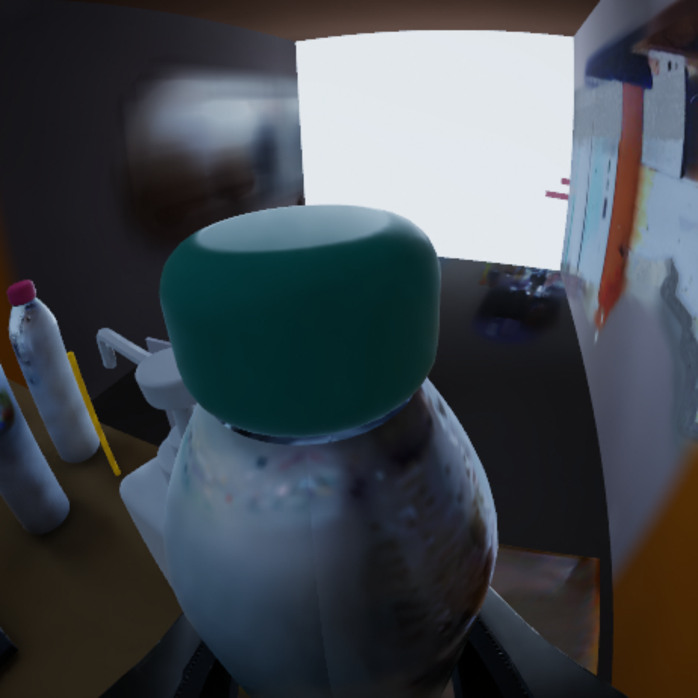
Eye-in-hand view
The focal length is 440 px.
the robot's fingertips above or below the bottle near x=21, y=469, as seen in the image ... below
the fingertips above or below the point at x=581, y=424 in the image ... below
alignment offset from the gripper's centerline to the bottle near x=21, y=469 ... left: 24.7 centimeters, then down: 11.6 centimeters
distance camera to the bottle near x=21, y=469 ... 27.9 centimeters
